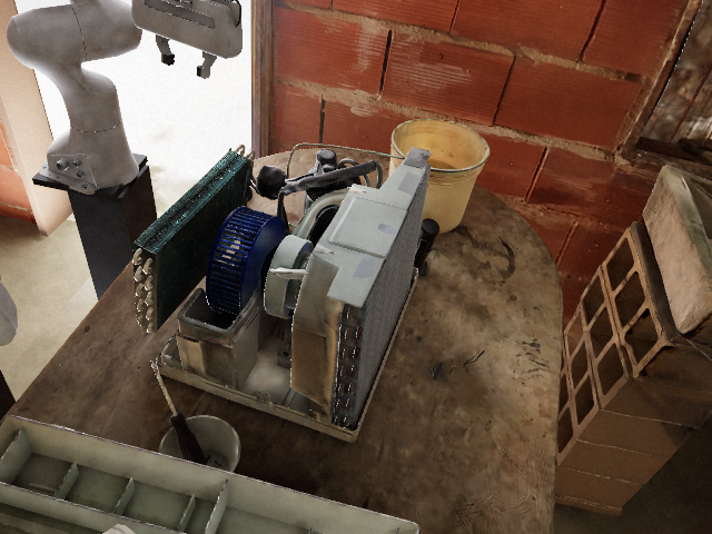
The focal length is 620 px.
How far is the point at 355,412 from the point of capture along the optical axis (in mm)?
970

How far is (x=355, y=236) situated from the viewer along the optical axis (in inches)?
34.57

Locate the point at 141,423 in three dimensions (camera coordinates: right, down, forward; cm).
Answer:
(-34.4, 25.1, 97.9)

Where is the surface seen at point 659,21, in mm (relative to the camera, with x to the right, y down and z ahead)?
(668, -542, 1394)

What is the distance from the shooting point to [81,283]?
2.248 metres

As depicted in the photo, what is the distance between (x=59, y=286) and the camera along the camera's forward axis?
2.226 m

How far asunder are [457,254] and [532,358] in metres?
0.298

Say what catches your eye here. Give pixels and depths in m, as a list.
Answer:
- screwdriver (177, 421): 0.869 m

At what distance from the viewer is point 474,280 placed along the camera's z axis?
1.294 m

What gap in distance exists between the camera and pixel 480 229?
4.661 feet

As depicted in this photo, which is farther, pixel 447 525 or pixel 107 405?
pixel 107 405

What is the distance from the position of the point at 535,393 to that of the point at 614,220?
842mm

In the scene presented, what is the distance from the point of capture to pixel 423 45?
1556mm

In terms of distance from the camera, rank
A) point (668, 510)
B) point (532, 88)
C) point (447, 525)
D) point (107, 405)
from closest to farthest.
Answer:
1. point (447, 525)
2. point (107, 405)
3. point (532, 88)
4. point (668, 510)

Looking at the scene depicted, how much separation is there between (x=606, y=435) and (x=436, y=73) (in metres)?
1.020

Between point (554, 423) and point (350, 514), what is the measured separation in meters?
0.601

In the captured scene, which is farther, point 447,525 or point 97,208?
point 97,208

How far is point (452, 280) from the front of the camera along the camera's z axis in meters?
1.288
